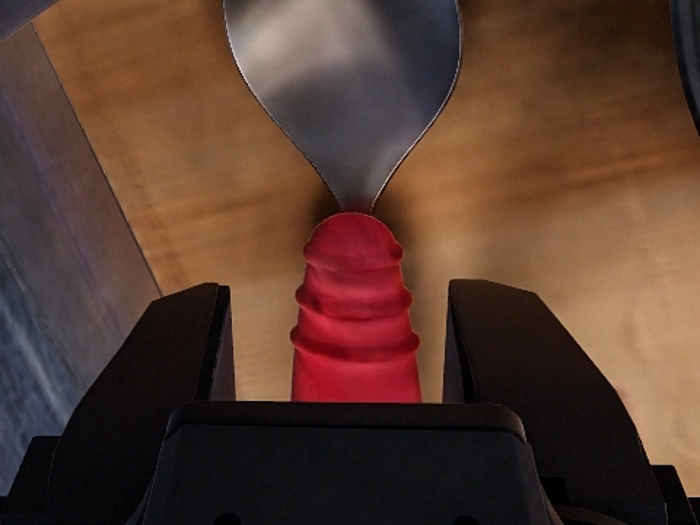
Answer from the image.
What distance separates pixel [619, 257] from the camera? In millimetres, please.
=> 160 mm
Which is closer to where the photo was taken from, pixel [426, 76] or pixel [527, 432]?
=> pixel [527, 432]
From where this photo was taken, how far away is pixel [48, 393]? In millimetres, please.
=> 181 mm
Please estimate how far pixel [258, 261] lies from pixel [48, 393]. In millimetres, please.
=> 42 mm
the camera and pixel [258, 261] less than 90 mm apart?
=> no
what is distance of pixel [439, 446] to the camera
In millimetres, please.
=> 81 mm
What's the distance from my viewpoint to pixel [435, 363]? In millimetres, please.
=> 174 mm
